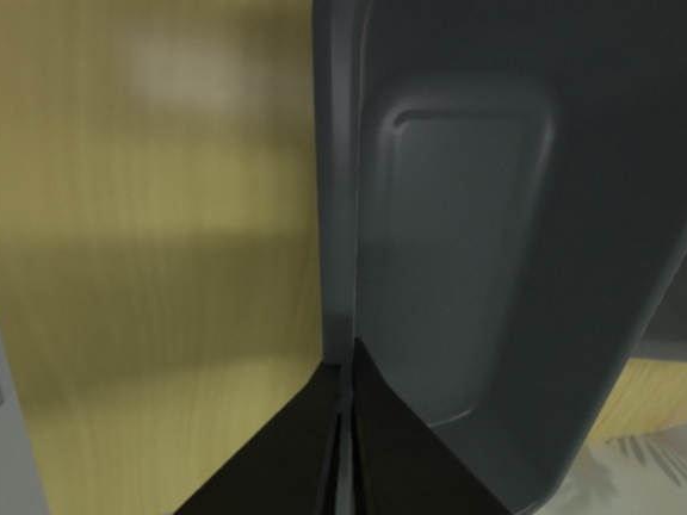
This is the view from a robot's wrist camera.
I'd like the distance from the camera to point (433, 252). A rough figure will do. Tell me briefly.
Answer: Close to 14 centimeters.
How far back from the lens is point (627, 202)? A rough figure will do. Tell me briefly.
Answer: Somewhere near 11 centimeters.
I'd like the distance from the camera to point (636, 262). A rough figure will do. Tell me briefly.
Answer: Close to 12 centimeters.
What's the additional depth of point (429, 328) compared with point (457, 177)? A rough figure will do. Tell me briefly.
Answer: Depth difference is 3 centimeters.
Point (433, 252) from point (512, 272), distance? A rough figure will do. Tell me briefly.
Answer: roughly 5 centimeters
